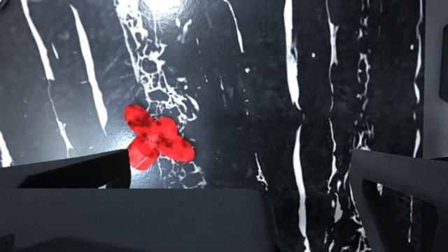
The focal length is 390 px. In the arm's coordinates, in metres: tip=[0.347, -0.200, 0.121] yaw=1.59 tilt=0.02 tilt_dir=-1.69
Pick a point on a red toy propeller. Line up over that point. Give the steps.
Red toy propeller: at (142, 145)
Going straight down, the gripper lands at: (236, 82)
Offset right in the picture ~ -0.064 m
Offset up in the picture ~ -0.040 m
Picture right, in the arm's axes = (cos(yaw), sin(yaw)) = (cos(1.59), sin(1.59)) = (-0.019, 1.000)
Picture up, in the arm's axes = (-sin(yaw), cos(yaw)) = (-1.000, -0.019)
Move = offset right * picture right + offset up * picture up = -0.064 * (-0.019, 1.000) + (-0.040) * (-1.000, -0.019) = (0.041, -0.063) m
New position = tip + move = (0.347, -0.200) + (0.041, -0.063) = (0.388, -0.263) m
Length of the move = sqrt(0.041**2 + (-0.063)**2) = 0.075 m
Lined up before moving (within 0.02 m)? 0.075 >= 0.02, so no
